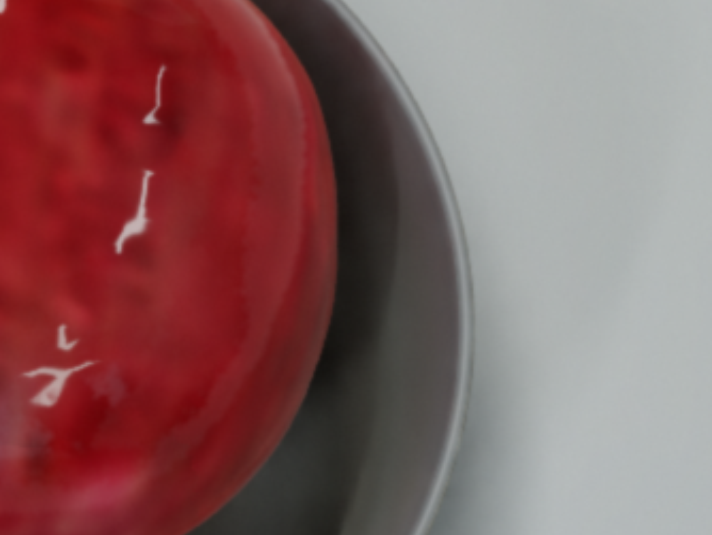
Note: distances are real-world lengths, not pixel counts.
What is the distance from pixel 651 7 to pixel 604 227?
3.0 centimetres

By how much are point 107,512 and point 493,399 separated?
0.262 feet

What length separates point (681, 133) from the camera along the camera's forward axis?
645mm

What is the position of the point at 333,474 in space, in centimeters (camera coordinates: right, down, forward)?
(-0.3, 2.5, 62.4)

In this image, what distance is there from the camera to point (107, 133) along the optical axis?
0.558 meters

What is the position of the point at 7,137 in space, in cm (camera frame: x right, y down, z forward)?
(-3.8, -1.4, 55.5)

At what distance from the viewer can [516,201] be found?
642 mm

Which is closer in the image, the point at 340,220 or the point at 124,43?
the point at 124,43

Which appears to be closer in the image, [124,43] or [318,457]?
[124,43]

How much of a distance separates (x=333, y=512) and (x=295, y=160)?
0.062 meters

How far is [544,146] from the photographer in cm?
64.5

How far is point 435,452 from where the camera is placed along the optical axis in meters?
0.584

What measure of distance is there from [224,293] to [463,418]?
0.034 metres

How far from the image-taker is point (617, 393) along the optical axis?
635 millimetres

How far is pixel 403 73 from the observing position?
64.8 centimetres

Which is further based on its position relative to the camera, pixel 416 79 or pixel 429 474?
pixel 416 79

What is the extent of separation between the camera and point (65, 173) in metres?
0.555

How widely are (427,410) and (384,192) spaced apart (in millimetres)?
29

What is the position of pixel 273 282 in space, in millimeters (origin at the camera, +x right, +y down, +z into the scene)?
(-9, 2, 572)

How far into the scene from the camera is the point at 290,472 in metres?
0.627

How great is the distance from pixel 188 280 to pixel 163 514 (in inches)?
1.14
